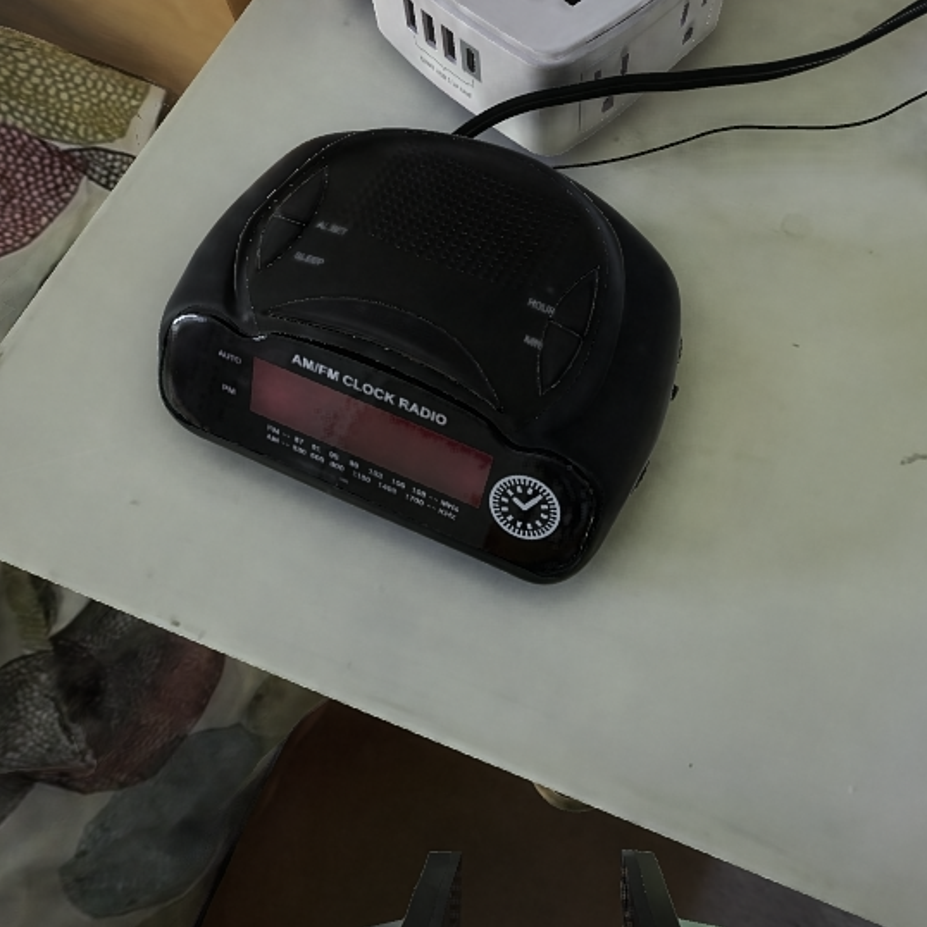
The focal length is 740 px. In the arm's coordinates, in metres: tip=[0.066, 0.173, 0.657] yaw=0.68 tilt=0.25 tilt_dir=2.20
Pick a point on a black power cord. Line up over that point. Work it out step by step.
Black power cord: pixel (827, 55)
Where the gripper would land: (527, 766)
Error right in the picture ~ 0.093 m
Error up in the picture ~ 0.232 m
Picture right, in the arm's axes = (cos(yaw), sin(yaw)) = (cos(0.68), sin(0.68)) = (0.778, 0.629)
Picture up, in the arm's axes = (-sin(yaw), cos(yaw)) = (-0.629, 0.778)
Move = error right * picture right + error up * picture up = 0.093 * (0.778, 0.629) + 0.232 * (-0.629, 0.778) = (-0.074, 0.239) m
Goal = tip + move = (0.066, 0.173) + (-0.074, 0.239) = (-0.008, 0.412) m
Length of the move = sqrt((-0.074)**2 + 0.239**2) = 0.250 m
Lined up already (within 0.02 m)? 0.250 >= 0.02, so no
